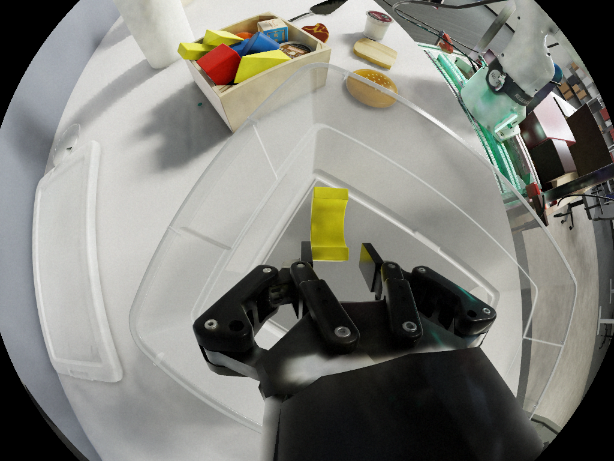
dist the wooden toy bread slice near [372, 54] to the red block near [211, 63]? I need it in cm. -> 24.1 centimeters
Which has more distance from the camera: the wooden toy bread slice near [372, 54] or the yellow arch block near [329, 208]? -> the wooden toy bread slice
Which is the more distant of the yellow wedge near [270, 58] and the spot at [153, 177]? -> the spot at [153, 177]
